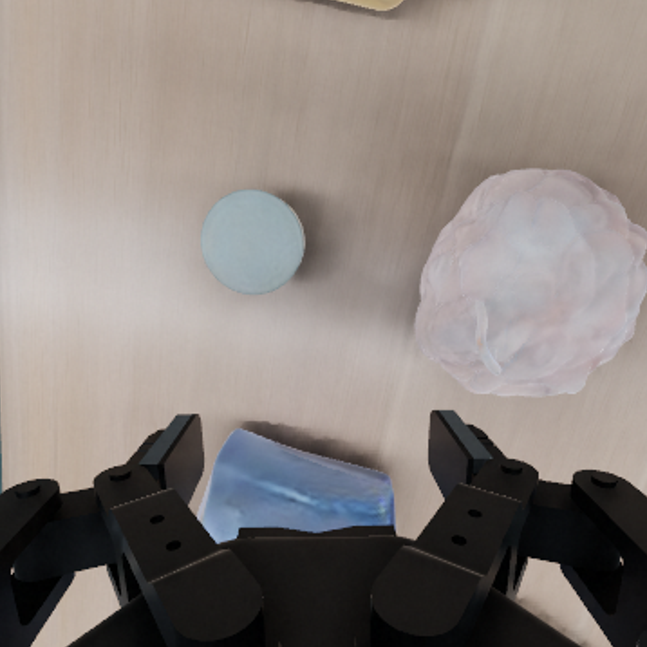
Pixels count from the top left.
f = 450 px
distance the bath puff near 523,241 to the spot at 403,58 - 12.6 centimetres
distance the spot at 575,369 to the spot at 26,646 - 23.7 centimetres
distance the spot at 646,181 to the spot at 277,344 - 24.0 centimetres
